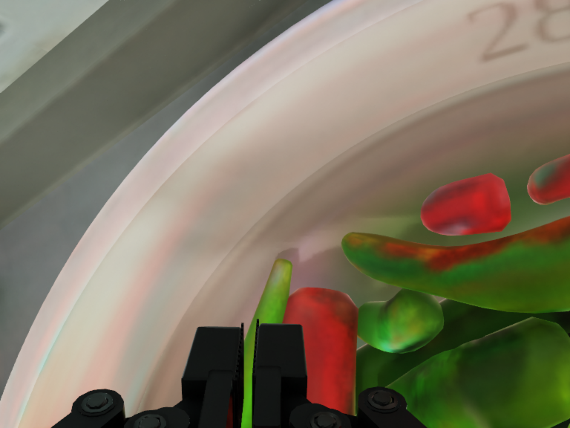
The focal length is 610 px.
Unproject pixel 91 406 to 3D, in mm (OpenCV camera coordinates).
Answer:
(-28, 28, 90)

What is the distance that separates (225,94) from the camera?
0.123 metres

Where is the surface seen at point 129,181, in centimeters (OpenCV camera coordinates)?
(-3.3, -0.7, 13.1)

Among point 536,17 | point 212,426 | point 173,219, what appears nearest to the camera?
point 212,426

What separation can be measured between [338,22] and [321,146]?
0.032m

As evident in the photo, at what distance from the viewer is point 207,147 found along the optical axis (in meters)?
0.124

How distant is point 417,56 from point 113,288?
0.269ft

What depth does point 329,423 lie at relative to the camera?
86 mm

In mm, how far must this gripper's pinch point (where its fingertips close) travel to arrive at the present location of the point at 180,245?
31

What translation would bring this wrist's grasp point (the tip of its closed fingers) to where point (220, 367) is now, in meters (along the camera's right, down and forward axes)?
(-0.004, 0.000, -0.023)

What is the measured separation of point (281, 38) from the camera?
119 mm

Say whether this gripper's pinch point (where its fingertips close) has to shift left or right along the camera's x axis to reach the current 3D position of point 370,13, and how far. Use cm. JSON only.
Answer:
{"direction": "right", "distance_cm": 2.2}

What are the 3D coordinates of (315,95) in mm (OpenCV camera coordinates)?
(6, -24, 124)

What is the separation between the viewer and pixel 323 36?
4.47 inches

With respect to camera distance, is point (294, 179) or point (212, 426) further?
point (294, 179)

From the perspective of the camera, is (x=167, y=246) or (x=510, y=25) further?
(x=167, y=246)

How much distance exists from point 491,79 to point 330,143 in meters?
0.036

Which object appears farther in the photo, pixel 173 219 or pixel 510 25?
pixel 173 219

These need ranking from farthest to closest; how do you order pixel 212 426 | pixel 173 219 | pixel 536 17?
pixel 173 219 → pixel 536 17 → pixel 212 426

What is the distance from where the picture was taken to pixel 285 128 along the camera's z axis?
129 mm

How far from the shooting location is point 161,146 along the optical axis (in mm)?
129

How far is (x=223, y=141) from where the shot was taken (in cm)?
12.5

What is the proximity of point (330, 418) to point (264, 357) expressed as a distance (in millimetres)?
19

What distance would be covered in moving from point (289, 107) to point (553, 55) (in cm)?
5.3

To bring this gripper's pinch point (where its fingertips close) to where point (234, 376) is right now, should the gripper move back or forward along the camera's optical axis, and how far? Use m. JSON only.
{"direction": "back", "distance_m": 0.025}

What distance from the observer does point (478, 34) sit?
0.380 ft

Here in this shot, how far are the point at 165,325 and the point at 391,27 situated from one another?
0.089m
